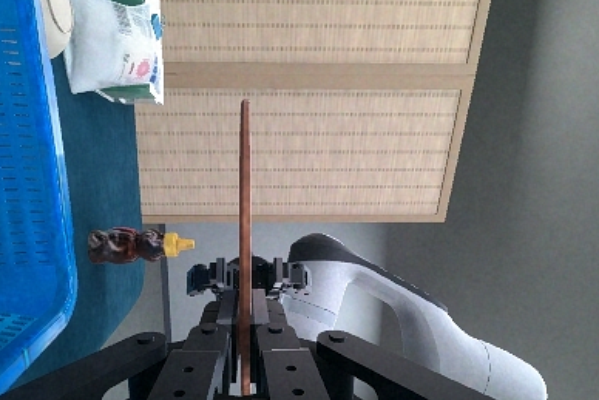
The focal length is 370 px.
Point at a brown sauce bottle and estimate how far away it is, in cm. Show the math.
Location: (152, 249)
Opposite edges: (87, 245), (163, 245)
Span in pixels = 163 − 87 = 76 px
Actual span ≈ 11.6 cm
Distance from the camera = focal length × actual span / span in pixels = 370 × 11.6 / 76 = 56.5 cm
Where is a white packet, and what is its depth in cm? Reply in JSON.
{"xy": [110, 42], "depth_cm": 51.8}
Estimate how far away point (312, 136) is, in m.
1.242
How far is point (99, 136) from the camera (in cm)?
63.0
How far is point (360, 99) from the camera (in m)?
1.202
